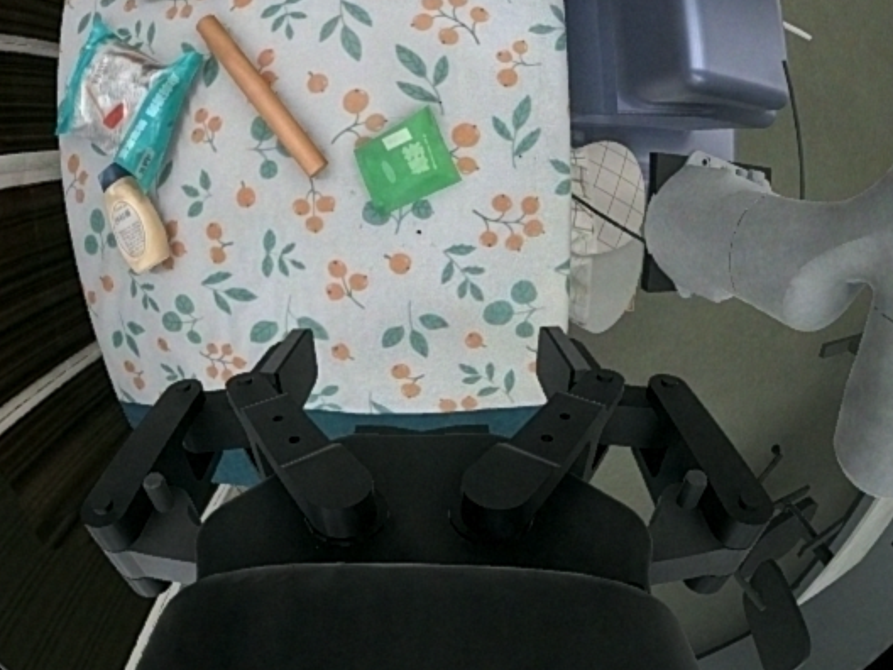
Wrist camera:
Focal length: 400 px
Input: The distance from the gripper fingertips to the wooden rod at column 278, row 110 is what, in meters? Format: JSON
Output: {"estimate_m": 0.339}
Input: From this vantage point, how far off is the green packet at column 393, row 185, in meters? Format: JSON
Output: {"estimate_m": 0.413}
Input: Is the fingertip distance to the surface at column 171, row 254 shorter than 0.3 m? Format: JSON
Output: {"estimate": false}
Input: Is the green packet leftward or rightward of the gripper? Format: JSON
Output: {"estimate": "left"}
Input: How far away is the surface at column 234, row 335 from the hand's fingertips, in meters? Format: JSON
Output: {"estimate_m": 0.413}
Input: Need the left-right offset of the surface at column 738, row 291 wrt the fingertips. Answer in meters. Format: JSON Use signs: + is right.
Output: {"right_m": 0.287}
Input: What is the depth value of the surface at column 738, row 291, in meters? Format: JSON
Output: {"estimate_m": 0.309}
